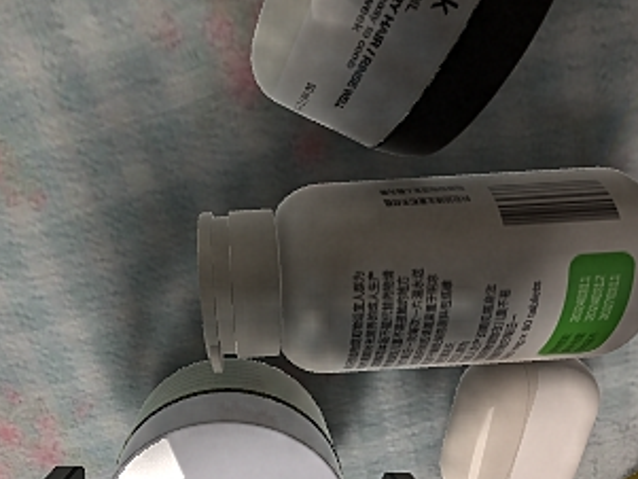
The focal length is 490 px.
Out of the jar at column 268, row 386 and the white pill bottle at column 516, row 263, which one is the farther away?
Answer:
The jar
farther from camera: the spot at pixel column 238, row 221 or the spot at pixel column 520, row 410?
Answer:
The spot at pixel column 520, row 410
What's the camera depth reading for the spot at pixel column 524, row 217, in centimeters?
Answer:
11.7 centimetres
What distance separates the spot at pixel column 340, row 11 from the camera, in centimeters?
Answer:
9.8 centimetres
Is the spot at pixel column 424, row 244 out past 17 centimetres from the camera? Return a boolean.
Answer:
False
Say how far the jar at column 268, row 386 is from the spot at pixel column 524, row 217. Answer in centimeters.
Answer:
7.5 centimetres
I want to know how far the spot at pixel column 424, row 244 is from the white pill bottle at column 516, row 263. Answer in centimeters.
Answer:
2.0 centimetres
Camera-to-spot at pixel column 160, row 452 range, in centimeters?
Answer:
10.7 centimetres
